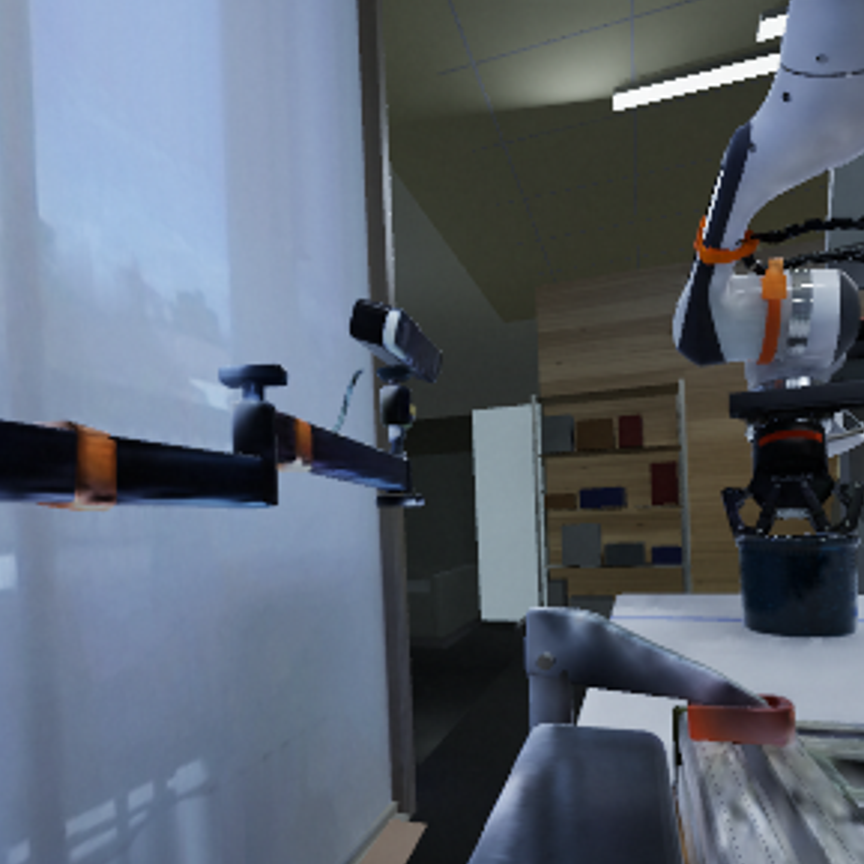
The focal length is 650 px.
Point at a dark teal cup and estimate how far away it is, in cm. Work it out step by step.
Pixel: (817, 569)
Edges: (798, 535), (798, 636)
Span in the image = 636 − 535 = 101 px
Physical span ≈ 9.3 cm
Distance = focal length × physical span / span in the image = 650 × 9.3 / 101 = 59.9 cm
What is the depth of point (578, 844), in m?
0.139
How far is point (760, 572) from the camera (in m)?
0.626
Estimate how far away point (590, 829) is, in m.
0.146
